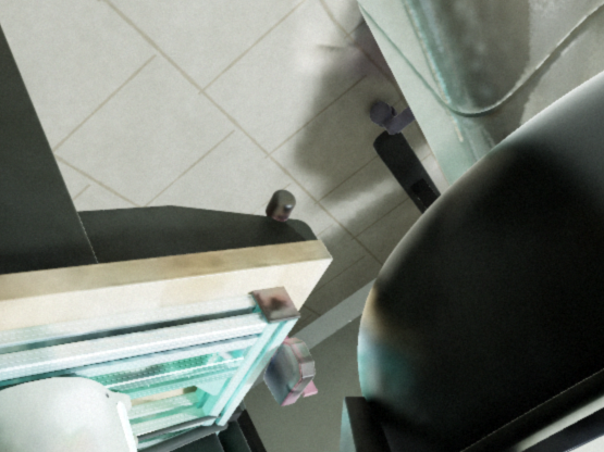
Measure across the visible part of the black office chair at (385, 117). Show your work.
Actual size ≈ 11.0 cm
Endpoints: (368, 114), (412, 122)
Size in the image = sqrt((412 - 368)^2 + (122 - 114)^2) = 45 px
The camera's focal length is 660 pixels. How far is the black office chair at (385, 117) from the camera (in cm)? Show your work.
Depth = focal length * actual size / size in the image = 660 * 11.0 / 45 = 161.3 cm
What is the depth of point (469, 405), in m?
0.12
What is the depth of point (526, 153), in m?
0.12
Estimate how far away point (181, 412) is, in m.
0.76
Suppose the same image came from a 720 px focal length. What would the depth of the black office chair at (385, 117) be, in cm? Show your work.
Depth = focal length * actual size / size in the image = 720 * 11.0 / 45 = 176.0 cm
